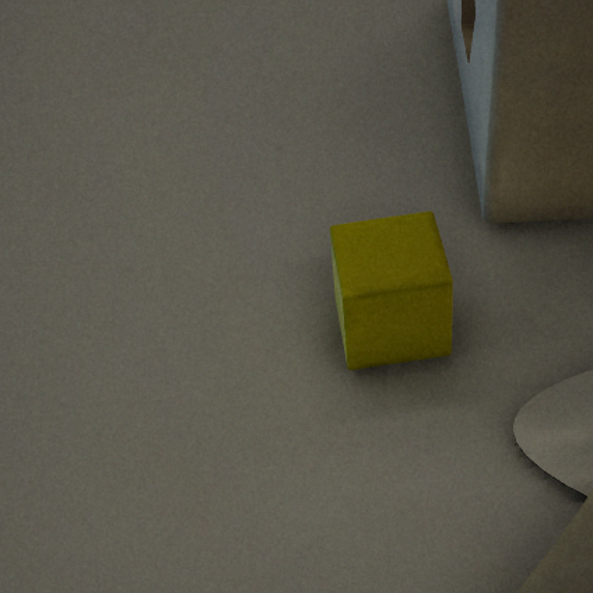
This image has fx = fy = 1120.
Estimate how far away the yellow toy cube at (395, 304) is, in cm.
31.5
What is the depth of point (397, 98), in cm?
40.6
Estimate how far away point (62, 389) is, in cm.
31.7
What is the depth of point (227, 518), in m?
0.284
